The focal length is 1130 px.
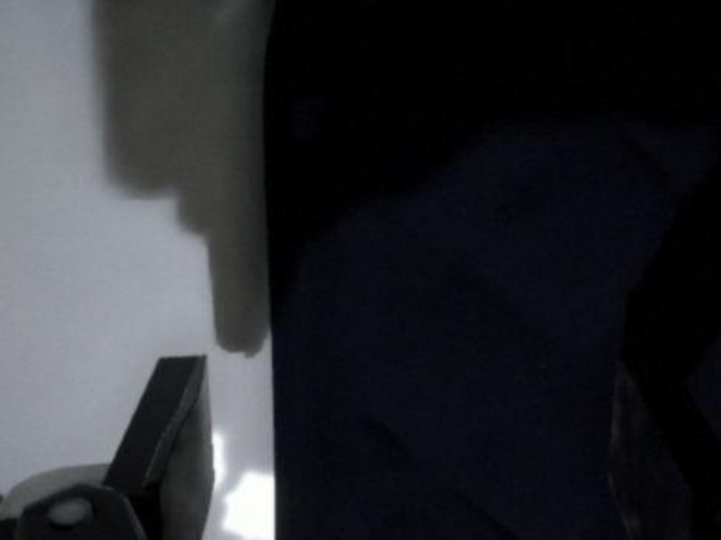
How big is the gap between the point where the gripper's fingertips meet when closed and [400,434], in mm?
11

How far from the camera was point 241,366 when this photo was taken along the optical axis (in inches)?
7.12

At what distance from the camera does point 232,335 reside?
0.179m

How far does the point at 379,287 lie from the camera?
16.7 centimetres

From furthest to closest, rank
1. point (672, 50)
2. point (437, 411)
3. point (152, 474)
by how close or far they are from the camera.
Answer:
point (437, 411) → point (672, 50) → point (152, 474)

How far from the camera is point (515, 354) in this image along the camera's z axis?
0.169m

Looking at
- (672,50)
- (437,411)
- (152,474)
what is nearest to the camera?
(152,474)

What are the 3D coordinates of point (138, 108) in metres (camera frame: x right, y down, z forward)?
(-0.033, -0.024, 0.166)

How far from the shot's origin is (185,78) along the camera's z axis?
6.47 inches

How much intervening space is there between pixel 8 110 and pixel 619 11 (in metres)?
0.089

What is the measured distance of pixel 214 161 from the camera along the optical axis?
169 mm

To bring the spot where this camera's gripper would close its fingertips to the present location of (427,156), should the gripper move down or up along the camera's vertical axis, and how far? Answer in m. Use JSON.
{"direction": "up", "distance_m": 0.035}

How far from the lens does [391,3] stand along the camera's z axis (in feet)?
0.497

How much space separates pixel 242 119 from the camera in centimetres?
16.6

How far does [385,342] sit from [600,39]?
54mm

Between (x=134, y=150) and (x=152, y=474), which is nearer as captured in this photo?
(x=152, y=474)

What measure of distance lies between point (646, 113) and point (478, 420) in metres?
0.053

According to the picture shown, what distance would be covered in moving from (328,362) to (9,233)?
5.3 centimetres

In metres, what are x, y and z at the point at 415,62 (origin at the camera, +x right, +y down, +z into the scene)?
(0.008, -0.029, 0.155)

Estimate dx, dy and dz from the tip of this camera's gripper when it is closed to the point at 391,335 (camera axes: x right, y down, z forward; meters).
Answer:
(-0.003, -0.009, 0.002)

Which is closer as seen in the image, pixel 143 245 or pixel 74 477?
pixel 74 477

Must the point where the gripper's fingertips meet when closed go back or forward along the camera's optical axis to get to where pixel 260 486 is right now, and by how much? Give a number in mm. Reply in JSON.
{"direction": "forward", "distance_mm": 21}

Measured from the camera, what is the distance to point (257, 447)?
0.186m

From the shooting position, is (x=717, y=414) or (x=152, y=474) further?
(x=717, y=414)

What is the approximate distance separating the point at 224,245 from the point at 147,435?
4.3 centimetres

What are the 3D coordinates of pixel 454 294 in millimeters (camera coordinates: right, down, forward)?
(14, 4, 167)

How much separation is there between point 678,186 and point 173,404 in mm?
77
